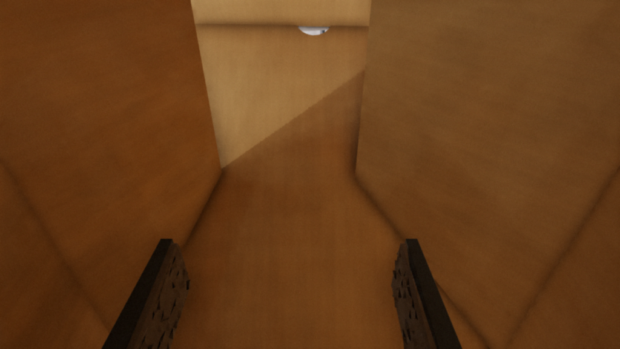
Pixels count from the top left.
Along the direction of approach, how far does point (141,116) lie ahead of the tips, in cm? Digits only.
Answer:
3.3
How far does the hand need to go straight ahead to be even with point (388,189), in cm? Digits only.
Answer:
4.6
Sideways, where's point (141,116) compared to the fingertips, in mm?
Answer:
left by 56
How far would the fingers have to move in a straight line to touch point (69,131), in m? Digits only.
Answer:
0.087
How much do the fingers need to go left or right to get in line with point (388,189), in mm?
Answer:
right by 46
